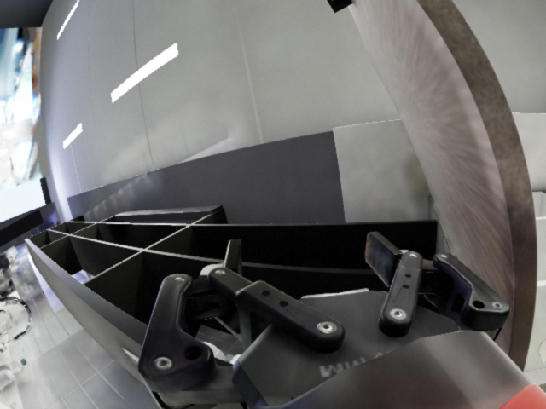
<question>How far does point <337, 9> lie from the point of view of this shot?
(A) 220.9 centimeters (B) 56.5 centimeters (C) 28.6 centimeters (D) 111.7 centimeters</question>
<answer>C</answer>
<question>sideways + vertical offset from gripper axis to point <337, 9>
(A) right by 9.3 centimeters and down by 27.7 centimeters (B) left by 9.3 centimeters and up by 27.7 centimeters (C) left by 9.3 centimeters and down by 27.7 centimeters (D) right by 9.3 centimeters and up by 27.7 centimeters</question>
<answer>D</answer>
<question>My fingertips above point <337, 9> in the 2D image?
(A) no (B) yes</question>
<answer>A</answer>
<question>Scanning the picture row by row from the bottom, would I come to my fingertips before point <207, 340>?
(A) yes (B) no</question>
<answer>B</answer>
